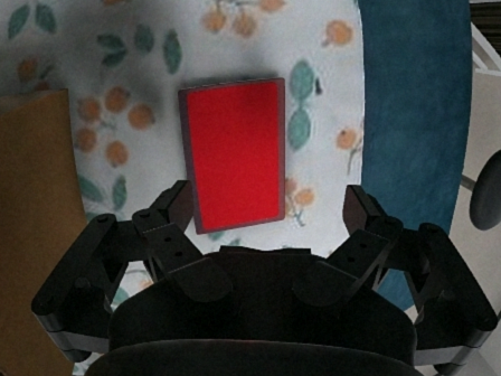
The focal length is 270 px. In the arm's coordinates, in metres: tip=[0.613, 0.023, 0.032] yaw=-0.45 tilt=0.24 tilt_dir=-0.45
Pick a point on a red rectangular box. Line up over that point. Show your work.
Red rectangular box: at (252, 125)
Spot straight below the gripper: (249, 156)
Error right in the image ≈ 0.002 m
Error up in the image ≈ 0.025 m
Image right, in the arm's axes = (cos(yaw), sin(yaw)) = (cos(-0.45), sin(-0.45)) = (0.900, -0.435)
Image up, in the arm's axes = (-sin(yaw), cos(yaw)) = (0.435, 0.900)
Move = error right · image right + error up · image up = 0.002 · (0.900, -0.435) + 0.025 · (0.435, 0.900) = (0.013, 0.022) m
New position = tip + move = (0.613, 0.023) + (0.013, 0.022) = (0.626, 0.045) m
Distance to move = √(0.013² + 0.022²) = 0.026 m
Lined up before moving (within 0.02 m)? 0.026 ≥ 0.02, so no
